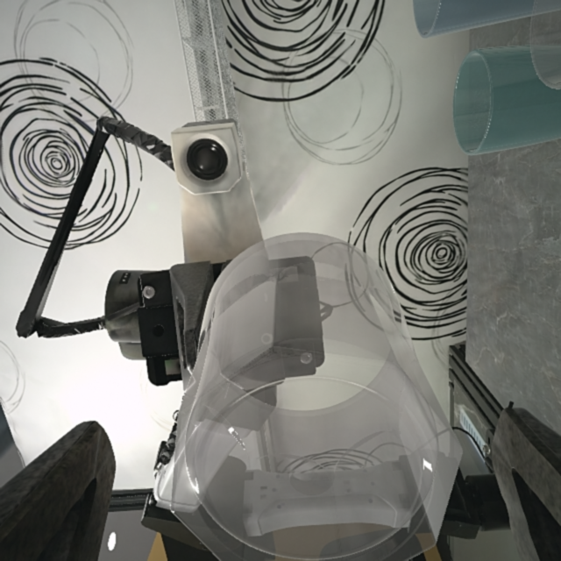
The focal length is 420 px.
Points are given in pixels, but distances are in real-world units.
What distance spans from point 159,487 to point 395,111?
2.098ft

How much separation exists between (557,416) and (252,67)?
0.645m

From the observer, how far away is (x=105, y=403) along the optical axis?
87.7 centimetres

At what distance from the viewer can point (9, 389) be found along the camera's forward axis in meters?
0.883

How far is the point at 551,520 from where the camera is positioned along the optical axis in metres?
0.086

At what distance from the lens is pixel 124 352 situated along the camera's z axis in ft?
1.123

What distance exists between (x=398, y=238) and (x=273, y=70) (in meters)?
0.352

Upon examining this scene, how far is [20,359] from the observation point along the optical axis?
860 mm

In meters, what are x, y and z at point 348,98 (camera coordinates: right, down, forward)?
(0.111, -0.297, 0.693)

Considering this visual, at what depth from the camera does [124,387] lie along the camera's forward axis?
2.834 feet

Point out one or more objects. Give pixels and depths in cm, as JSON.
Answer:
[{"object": "clear glass", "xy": [311, 428], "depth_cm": 9.3}, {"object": "white wire basket", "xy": [219, 30], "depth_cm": 60.3}]

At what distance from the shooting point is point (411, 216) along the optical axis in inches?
29.32

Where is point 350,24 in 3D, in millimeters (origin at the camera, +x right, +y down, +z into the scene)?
(108, -398, 660)

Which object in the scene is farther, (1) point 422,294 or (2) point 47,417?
(2) point 47,417

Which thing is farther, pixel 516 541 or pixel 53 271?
pixel 53 271

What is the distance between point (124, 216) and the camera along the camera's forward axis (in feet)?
2.503

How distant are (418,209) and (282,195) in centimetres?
23.9

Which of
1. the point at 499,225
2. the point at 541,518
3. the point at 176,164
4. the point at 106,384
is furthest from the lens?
the point at 106,384
